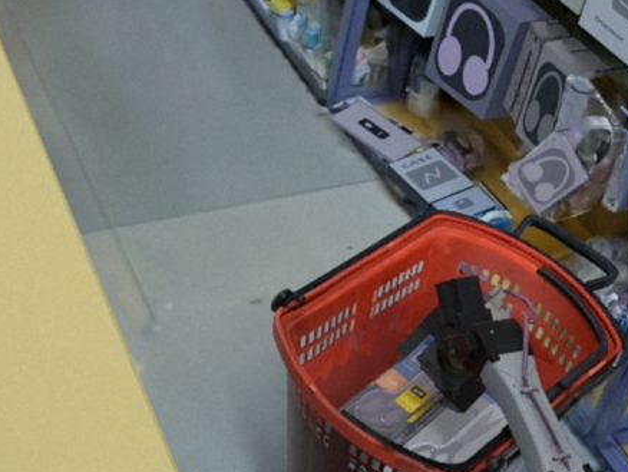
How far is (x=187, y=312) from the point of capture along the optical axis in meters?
2.18

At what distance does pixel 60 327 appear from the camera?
0.88 metres

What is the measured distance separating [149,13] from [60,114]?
1.589 feet

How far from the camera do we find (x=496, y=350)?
156.5 centimetres

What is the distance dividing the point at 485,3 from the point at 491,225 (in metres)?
0.54

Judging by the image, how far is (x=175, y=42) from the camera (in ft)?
9.28

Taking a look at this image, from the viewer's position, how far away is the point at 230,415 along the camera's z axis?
2022 mm

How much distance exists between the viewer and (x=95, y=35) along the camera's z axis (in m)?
2.79

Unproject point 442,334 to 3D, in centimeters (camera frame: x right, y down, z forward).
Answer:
(19.0, 14.5, 176.0)

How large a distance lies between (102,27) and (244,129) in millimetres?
499

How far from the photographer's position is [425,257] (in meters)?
1.90

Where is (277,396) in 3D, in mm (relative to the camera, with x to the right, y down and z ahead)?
(-65, 279, 2070)

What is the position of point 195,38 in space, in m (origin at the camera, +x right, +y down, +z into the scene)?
(-0.293, -0.491, 2.857)

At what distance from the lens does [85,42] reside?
276.5cm

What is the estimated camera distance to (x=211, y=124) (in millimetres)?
2611
